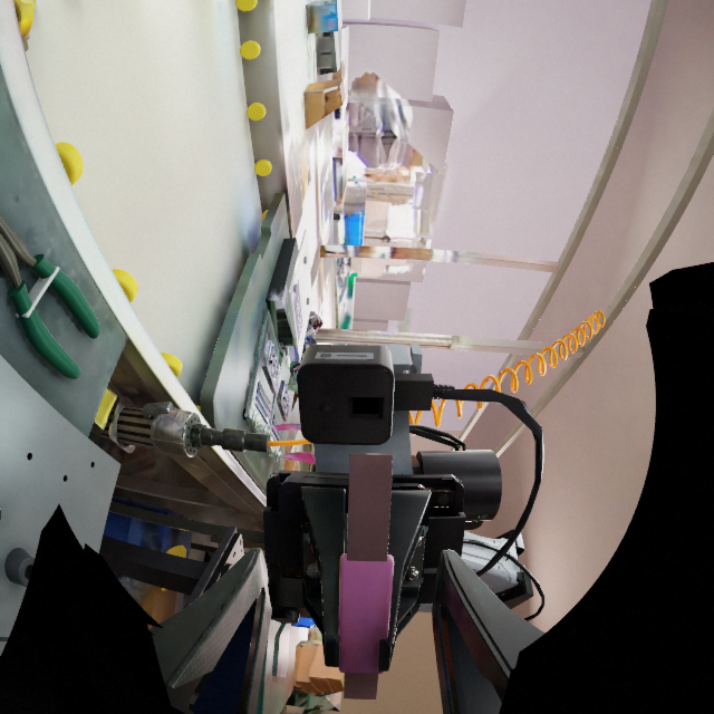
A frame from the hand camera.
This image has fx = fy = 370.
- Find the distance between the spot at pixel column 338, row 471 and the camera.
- About 193 millimetres.
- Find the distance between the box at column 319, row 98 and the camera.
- About 846 millimetres.
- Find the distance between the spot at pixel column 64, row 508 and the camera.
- About 171 millimetres.
